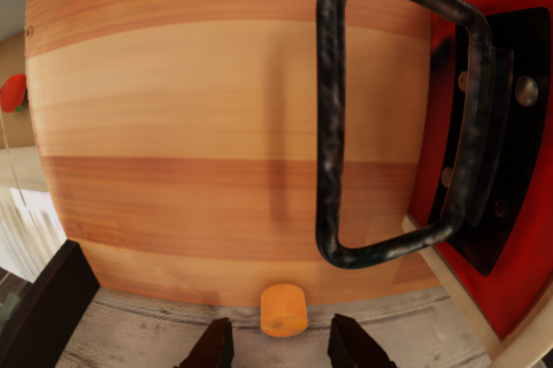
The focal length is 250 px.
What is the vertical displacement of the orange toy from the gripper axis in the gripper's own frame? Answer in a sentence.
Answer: The end-effector-frame vertical offset from the gripper line to the orange toy comes out to 11 mm up.
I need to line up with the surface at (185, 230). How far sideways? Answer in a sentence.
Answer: Relative to the jaws, the side-to-side position of the surface at (185, 230) is 52 mm left.
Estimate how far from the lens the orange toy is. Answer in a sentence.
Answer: From where the picture was taken, the orange toy is about 124 mm away.
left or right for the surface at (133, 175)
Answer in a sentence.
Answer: Compared with the jaws, the surface at (133, 175) is off to the left.
